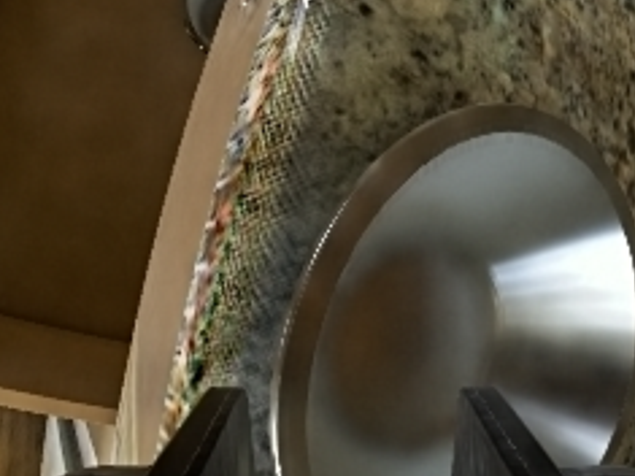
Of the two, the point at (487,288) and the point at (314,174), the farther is the point at (487,288).
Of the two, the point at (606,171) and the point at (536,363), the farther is the point at (536,363).
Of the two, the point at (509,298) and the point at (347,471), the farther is the point at (509,298).
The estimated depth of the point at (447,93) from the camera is 7.1in.
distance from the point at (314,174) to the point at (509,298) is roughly 3.4in
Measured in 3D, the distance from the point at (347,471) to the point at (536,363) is 3.2in.
